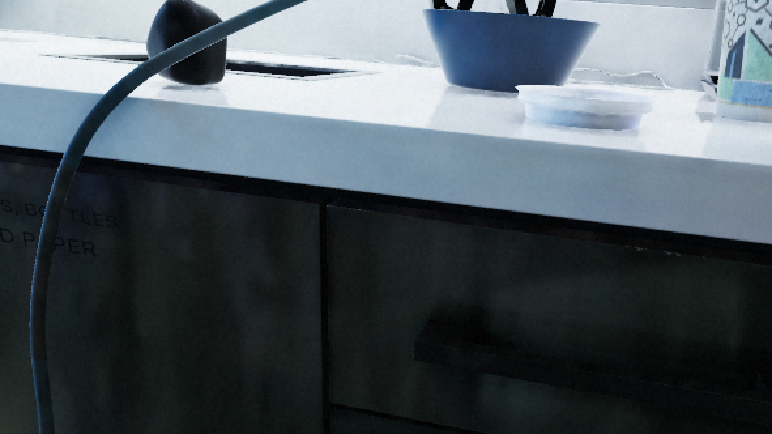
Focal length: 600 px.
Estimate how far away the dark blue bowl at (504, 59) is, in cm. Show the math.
Physical size ≈ 14.0 cm
Edge pixels: (433, 47), (581, 58)
Size in pixels = sqrt((581 - 433)^2 + (58 - 47)^2) = 148 px
Depth = focal length * physical size / size in pixels = 600 * 14.0 / 148 = 56.8 cm
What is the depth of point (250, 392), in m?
0.42
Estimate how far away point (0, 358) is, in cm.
46.2
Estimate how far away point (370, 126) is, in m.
0.33
